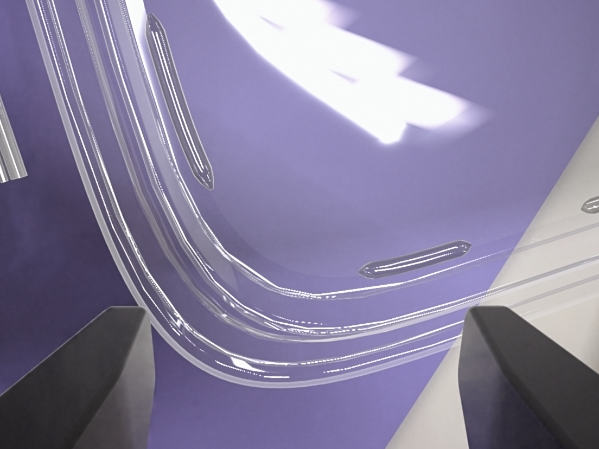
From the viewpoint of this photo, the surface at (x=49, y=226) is 17.0 cm away.
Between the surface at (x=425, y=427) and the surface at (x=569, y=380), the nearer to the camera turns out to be the surface at (x=569, y=380).
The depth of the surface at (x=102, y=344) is 7.4 cm.
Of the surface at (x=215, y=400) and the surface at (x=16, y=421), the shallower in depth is the surface at (x=16, y=421).
